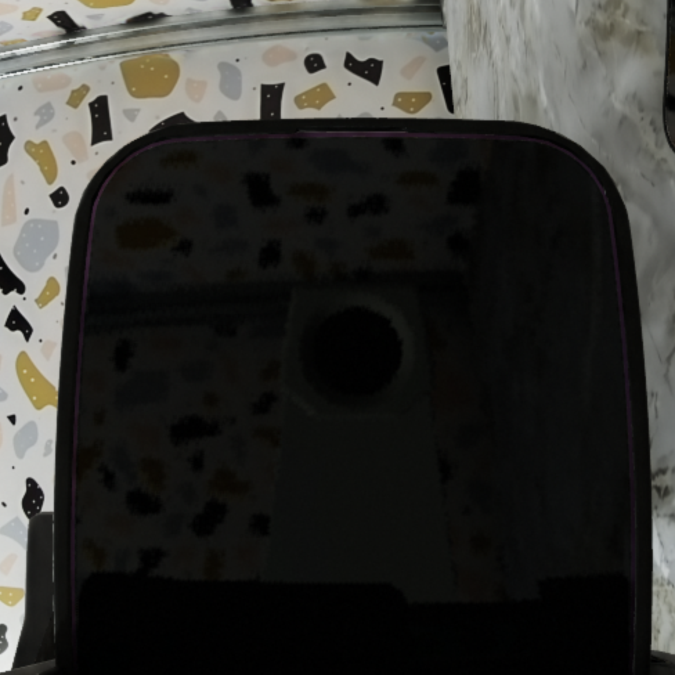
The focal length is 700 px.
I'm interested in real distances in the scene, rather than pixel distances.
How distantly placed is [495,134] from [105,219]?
0.054 meters

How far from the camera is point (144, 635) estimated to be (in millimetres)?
77

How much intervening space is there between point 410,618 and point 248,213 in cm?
5.4

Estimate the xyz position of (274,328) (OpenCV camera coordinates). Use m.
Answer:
(-0.008, -0.001, 0.085)

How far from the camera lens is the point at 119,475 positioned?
82 millimetres

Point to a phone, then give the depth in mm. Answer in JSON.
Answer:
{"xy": [461, 417], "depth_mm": 82}

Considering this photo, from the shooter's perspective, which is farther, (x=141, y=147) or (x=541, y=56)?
(x=541, y=56)

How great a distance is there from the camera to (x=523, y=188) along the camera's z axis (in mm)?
89

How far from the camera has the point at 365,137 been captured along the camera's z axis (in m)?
0.091

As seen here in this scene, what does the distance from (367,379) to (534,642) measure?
1.50 inches

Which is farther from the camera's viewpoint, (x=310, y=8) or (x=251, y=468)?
(x=310, y=8)

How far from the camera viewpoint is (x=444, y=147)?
0.090 metres

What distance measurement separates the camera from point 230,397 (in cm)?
8.3

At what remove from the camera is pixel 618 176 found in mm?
281

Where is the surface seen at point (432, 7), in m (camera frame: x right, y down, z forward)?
(0.099, -0.347, 0.674)

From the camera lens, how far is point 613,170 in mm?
286

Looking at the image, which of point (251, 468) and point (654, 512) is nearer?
point (251, 468)
